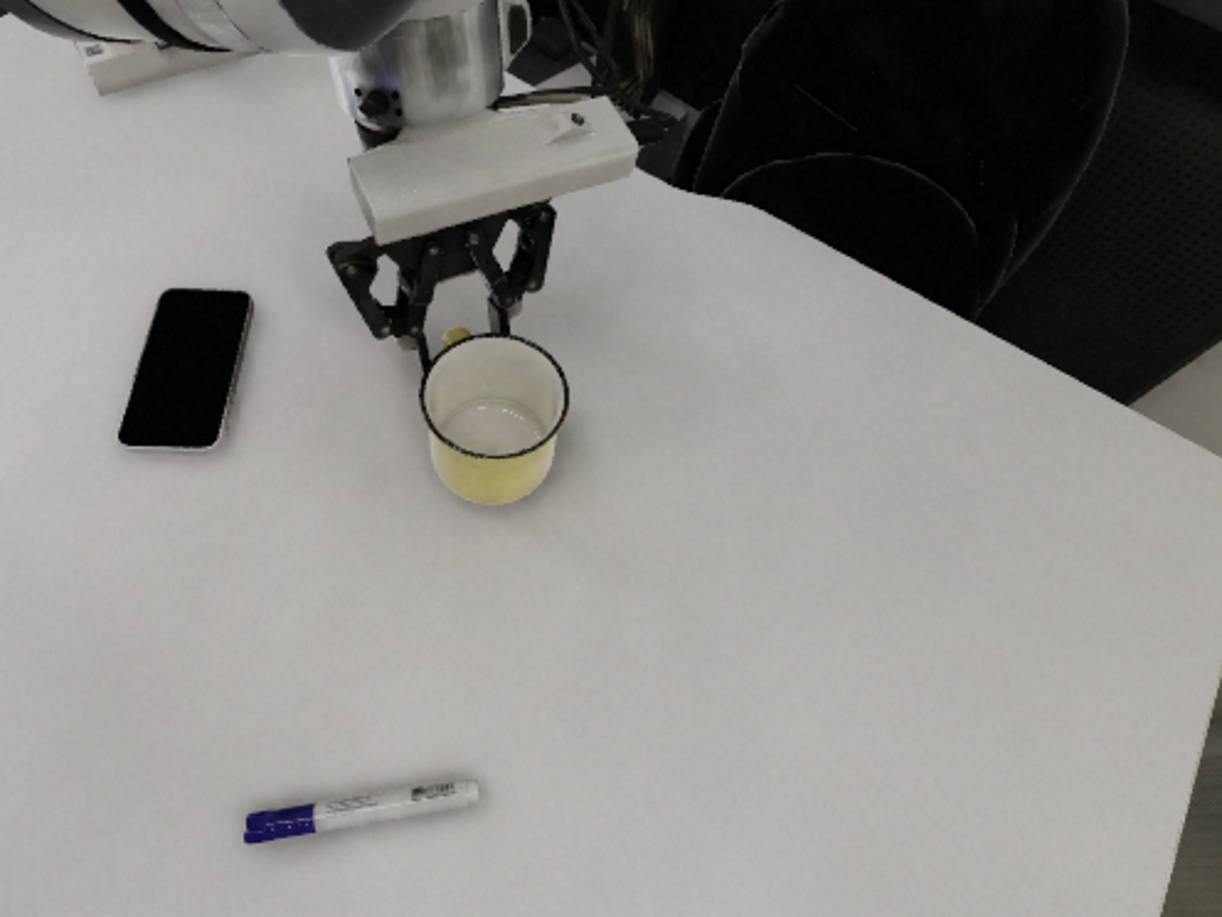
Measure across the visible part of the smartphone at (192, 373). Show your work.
Actual size ≈ 7.9 cm
Opposite edges: (138, 361), (238, 383)
Apparent size = √((238 - 138)² + (383 - 361)²) = 102 px
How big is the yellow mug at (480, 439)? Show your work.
Actual size ≈ 11.6 cm
Opposite edges: (462, 497), (513, 335)
Apparent size = √((513 - 462)² + (497 - 335)²) = 170 px
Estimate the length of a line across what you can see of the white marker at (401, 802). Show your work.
Actual size ≈ 9.3 cm
Opposite edges: (313, 817), (477, 790)
Apparent size = √((477 - 313)² + (817 - 790)²) = 166 px
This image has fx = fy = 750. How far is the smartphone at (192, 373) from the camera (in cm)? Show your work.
Depth = focal length · actual size / apparent size = 750 · 7.9 / 102 = 58.1 cm
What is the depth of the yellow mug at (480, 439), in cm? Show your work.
Depth = focal length · actual size / apparent size = 750 · 11.6 / 170 = 51.2 cm
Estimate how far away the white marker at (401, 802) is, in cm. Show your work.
Depth = focal length · actual size / apparent size = 750 · 9.3 / 166 = 42.0 cm
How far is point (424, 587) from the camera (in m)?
0.51
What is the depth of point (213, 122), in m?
0.71
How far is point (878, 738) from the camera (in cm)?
48.1
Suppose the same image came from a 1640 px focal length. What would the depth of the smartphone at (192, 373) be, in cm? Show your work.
Depth = focal length · actual size / apparent size = 1640 · 7.9 / 102 = 127.0 cm
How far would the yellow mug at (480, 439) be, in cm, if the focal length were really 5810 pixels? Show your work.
Depth = focal length · actual size / apparent size = 5810 · 11.6 / 170 = 396.4 cm
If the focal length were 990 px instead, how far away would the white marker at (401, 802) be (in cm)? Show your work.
Depth = focal length · actual size / apparent size = 990 · 9.3 / 166 = 55.5 cm
